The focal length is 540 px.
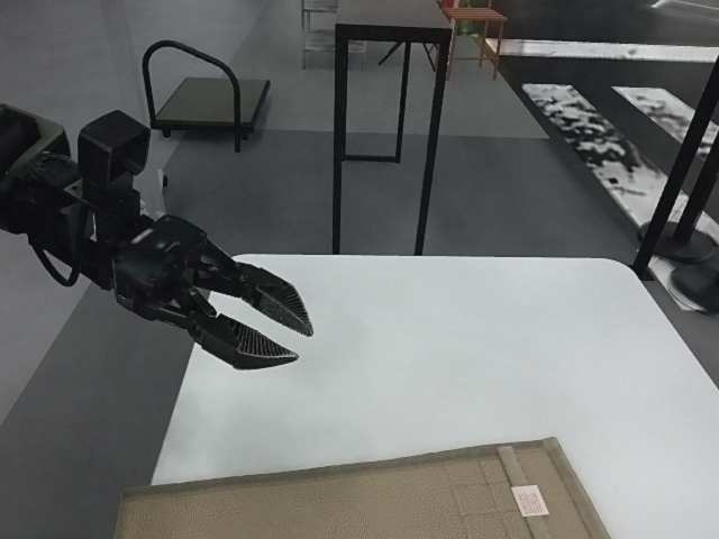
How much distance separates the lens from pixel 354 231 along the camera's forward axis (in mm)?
2347

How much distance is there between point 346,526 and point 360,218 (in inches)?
79.79

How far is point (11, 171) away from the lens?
18.41 inches

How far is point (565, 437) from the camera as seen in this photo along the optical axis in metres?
0.552

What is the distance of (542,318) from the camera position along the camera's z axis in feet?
2.294

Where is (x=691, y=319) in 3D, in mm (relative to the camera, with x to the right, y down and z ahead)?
(1202, 181, 1960)

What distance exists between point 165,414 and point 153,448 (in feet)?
0.364

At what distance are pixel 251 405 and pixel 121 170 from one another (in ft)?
0.892

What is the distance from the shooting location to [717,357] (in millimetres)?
1804

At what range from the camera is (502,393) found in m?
0.596

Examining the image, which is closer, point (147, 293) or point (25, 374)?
point (147, 293)

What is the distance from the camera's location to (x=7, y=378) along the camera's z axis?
1.604 m

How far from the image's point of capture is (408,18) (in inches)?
62.27

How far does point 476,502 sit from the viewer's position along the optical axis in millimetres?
486

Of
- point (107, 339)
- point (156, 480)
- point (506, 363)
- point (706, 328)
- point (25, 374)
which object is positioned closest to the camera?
point (156, 480)

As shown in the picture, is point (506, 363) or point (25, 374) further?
point (25, 374)

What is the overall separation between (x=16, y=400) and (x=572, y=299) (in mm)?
1539

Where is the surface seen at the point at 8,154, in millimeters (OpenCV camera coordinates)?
(-321, -105, 495)

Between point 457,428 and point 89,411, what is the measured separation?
1314mm

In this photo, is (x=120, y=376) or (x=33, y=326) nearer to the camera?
(x=120, y=376)

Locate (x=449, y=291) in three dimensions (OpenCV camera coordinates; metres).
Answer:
(0.123, 0.030, 0.739)

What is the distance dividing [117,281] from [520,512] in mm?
406

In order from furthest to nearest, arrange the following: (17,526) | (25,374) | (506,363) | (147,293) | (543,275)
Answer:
(25,374) → (17,526) → (543,275) → (506,363) → (147,293)
